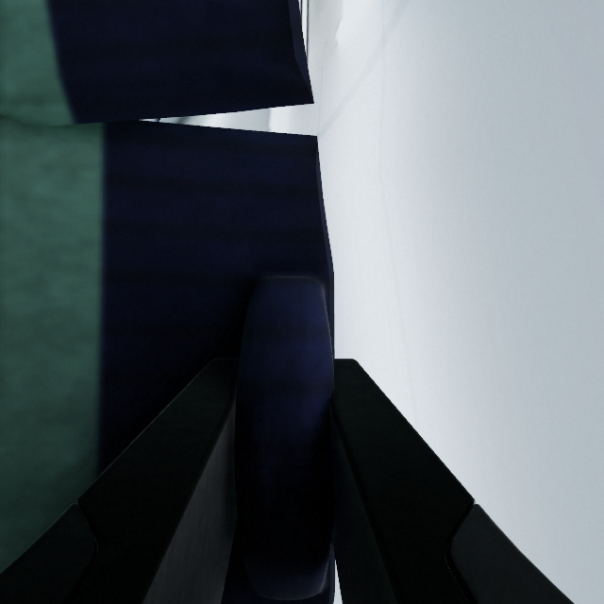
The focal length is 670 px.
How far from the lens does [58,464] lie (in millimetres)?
92

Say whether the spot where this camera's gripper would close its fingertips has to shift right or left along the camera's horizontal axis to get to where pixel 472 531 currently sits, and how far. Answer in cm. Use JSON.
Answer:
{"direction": "right", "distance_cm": 1.8}

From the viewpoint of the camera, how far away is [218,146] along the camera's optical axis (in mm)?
102

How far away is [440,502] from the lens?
63 mm

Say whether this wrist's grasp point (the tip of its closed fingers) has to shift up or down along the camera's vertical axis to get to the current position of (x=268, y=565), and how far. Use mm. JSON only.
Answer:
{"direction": "down", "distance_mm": 19}

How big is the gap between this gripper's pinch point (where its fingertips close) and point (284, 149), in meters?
0.038

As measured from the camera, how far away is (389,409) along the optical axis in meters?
0.080

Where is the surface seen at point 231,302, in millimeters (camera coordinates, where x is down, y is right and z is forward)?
(0, -10, 98)

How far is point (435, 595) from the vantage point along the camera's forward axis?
0.173ft

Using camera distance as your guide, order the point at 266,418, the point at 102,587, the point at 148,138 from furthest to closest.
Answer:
the point at 148,138 → the point at 266,418 → the point at 102,587

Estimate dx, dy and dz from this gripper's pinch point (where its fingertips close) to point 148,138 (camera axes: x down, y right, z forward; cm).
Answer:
(-3.8, -2.0, 0.1)

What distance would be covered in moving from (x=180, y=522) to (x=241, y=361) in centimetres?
2.7

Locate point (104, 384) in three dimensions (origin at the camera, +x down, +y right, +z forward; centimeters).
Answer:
(1.2, -2.8, 9.4)

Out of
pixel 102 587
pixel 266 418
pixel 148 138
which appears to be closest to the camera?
pixel 102 587

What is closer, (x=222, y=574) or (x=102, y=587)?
(x=102, y=587)

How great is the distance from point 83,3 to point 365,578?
7.9 cm

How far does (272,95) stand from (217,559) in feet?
0.194

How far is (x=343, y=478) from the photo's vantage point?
74 millimetres

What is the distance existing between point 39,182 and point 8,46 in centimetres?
1.8

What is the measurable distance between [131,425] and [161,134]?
4.3 cm

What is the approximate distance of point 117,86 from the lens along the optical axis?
0.091 metres

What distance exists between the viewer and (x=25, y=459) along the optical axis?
91 millimetres

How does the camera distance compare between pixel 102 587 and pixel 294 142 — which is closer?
pixel 102 587

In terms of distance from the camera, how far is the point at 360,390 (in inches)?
3.32

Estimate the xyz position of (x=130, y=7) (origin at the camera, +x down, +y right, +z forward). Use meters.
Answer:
(-0.039, -0.023, 0.088)
